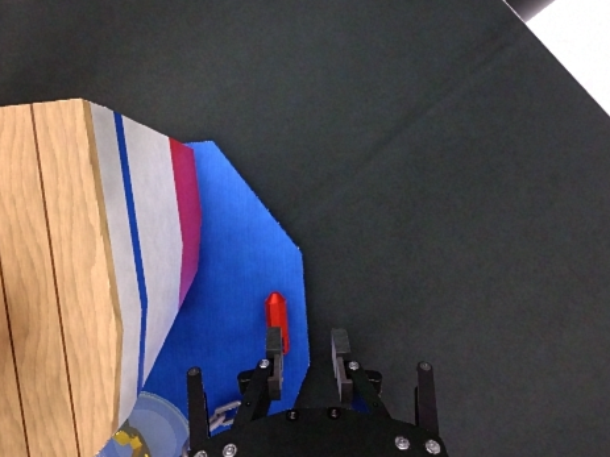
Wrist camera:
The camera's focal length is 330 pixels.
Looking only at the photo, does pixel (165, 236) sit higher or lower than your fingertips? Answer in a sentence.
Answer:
Pixel (165, 236) is higher in the photo.
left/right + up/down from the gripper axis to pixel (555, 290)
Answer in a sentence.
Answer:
Move the gripper 15.7 centimeters to the right and 1.3 centimeters up.
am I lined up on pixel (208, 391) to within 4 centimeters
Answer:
no
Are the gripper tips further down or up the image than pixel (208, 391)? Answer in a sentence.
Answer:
The gripper tips are further up in the image.
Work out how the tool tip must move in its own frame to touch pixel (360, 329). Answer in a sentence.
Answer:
In the end effector's frame, the offset from the fingertips to pixel (360, 329) is 3.8 centimeters to the right, 2.0 centimeters down and 3.5 centimeters forward.
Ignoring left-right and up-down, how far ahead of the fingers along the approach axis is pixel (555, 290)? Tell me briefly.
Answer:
Something like 3.1 centimeters.
